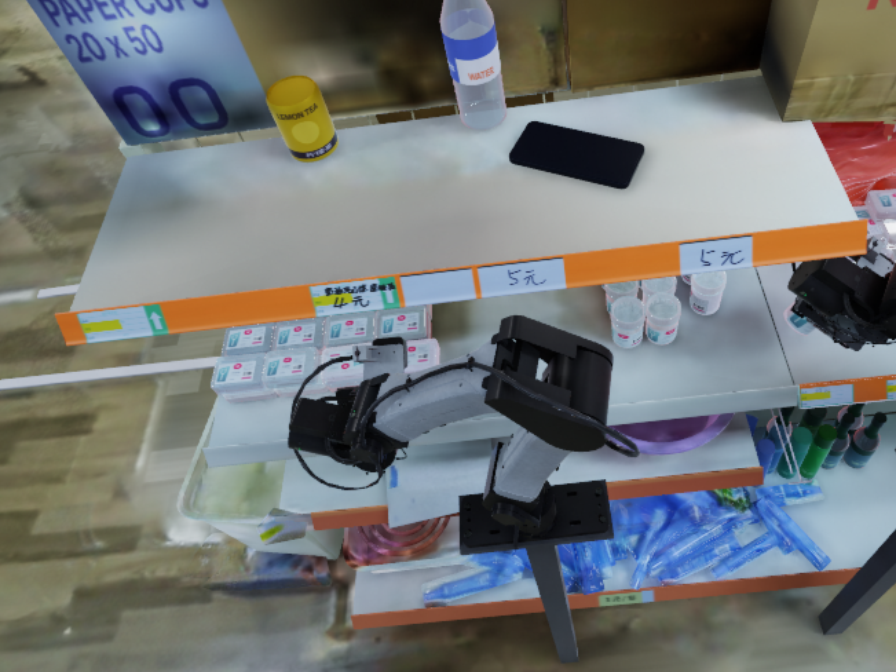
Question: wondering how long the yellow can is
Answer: 109 millimeters

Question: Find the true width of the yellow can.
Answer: 65 millimeters

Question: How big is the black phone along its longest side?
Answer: 157 millimeters

